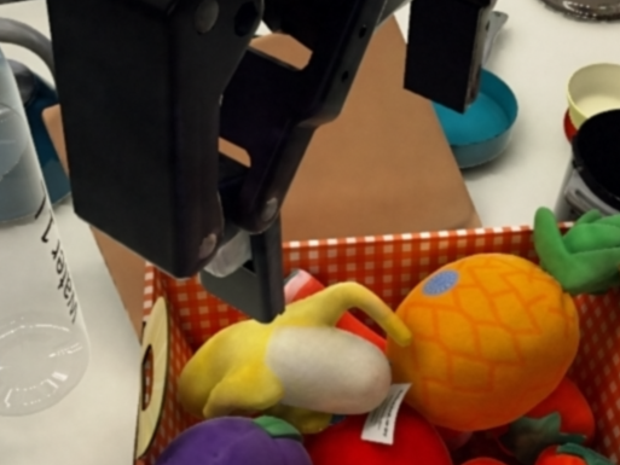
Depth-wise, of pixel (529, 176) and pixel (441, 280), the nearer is pixel (441, 280).
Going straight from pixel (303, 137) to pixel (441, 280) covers 310 mm.
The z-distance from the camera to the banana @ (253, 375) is 459 mm.
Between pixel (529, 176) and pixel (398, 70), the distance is 139 mm.
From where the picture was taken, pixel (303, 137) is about 181 mm away.
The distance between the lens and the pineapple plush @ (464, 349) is 455 mm.
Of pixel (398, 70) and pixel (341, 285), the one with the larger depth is pixel (398, 70).
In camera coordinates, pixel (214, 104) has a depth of 149 mm.
